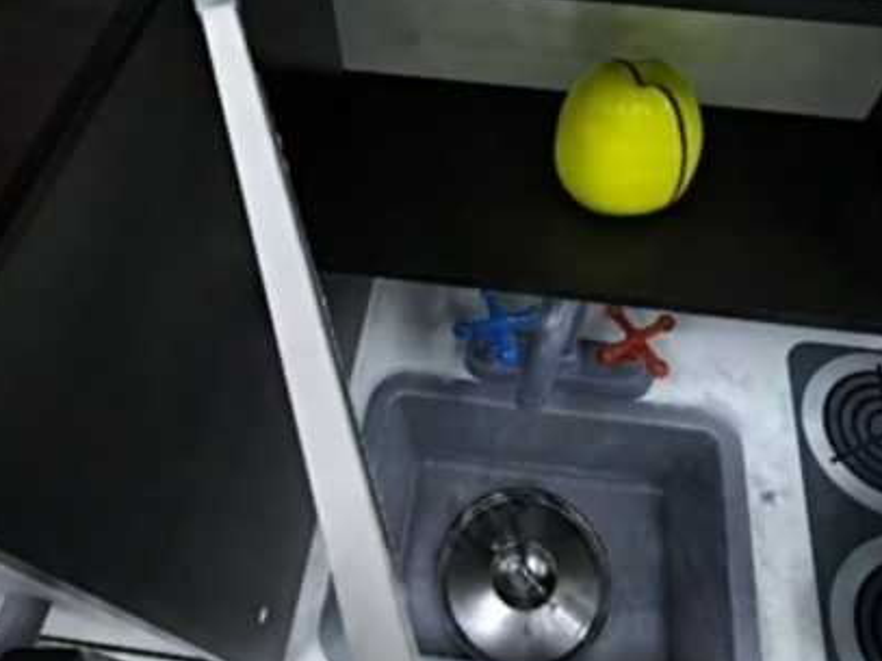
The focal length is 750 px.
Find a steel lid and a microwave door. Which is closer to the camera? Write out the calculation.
Steel lid: pixel (510, 516), depth ≈ 53.7 cm
Microwave door: pixel (319, 393), depth ≈ 14.2 cm
Comparison: 14.2 < 53.7
Answer: microwave door
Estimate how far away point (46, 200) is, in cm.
17.0
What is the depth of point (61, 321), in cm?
18.0
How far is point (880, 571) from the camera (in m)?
0.463
